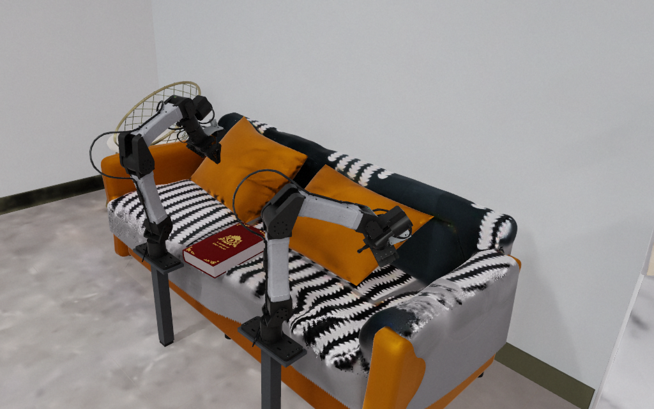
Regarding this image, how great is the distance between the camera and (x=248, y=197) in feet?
6.953

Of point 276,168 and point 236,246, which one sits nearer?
point 236,246

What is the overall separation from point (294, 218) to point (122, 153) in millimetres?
698

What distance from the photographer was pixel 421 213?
1816mm

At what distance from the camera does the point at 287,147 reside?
7.215 ft

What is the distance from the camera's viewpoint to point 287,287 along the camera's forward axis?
1381 millimetres

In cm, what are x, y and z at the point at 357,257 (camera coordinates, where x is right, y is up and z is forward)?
(10.2, -17.9, 172.3)

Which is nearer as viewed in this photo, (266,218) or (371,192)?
(266,218)

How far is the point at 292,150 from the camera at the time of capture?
2175 millimetres

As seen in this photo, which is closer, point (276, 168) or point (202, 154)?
point (202, 154)

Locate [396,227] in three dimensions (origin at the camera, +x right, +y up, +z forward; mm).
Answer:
(192, -62, 1411)

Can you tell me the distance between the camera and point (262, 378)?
1524 millimetres

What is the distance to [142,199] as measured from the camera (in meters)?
1.697

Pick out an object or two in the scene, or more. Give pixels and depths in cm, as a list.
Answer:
- red hardcover book (222, 256): 178.8 cm
- wire chair (168, 86): 294.0 cm

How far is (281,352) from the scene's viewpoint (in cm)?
140.4

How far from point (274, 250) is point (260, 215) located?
2.800ft

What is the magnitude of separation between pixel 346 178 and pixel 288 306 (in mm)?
752

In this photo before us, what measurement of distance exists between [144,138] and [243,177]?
0.598m
